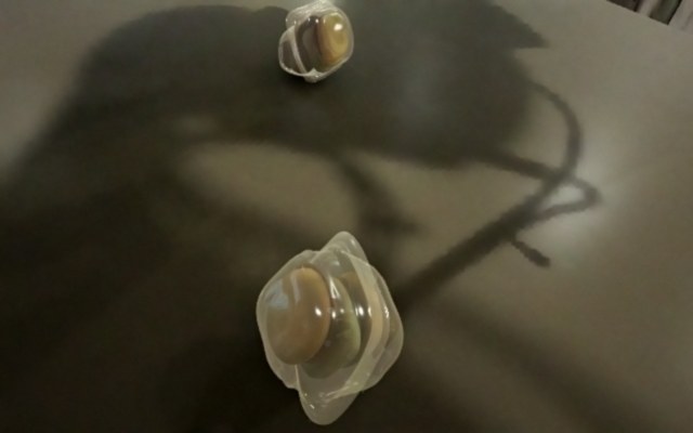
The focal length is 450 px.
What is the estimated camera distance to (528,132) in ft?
0.742

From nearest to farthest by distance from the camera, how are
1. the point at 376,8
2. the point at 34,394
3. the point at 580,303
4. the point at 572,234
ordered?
1. the point at 34,394
2. the point at 580,303
3. the point at 572,234
4. the point at 376,8

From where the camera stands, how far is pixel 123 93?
0.719ft

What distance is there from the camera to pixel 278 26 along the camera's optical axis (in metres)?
0.290

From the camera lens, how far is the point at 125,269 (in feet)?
0.482

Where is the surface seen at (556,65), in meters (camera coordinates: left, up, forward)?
(-0.131, 0.094, 0.285)

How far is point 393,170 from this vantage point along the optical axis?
0.195m

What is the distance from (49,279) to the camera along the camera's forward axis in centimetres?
14.1

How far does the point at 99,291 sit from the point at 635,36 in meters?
0.378

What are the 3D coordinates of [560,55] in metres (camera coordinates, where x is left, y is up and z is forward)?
(-0.139, 0.105, 0.296)

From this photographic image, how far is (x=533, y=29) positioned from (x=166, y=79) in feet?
0.822

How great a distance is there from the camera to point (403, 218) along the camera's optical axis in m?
0.175

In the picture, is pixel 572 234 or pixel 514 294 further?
pixel 572 234

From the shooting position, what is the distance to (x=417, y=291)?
15.1cm

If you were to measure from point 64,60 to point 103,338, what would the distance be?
0.176m

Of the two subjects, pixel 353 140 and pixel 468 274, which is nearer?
pixel 468 274

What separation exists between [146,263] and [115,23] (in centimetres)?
19.4
